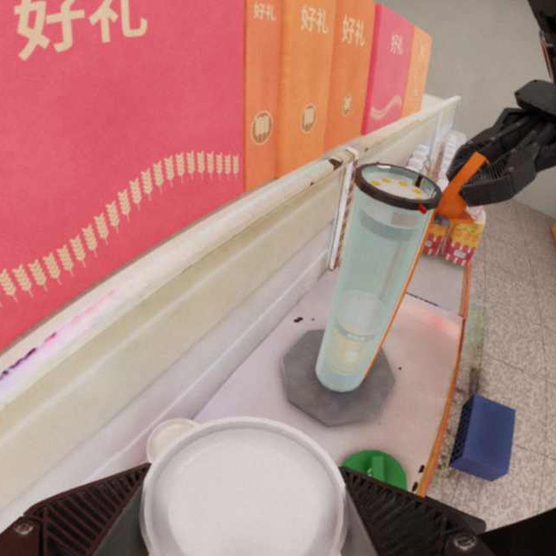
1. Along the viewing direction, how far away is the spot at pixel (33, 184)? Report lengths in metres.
around 0.195 m
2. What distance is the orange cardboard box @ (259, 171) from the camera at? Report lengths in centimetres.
around 44.7 cm
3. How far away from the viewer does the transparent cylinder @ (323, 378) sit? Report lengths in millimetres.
around 415 mm
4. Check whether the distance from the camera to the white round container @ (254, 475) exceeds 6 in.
no
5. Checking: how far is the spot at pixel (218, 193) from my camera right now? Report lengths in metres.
around 0.394 m
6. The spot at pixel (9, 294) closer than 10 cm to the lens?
no
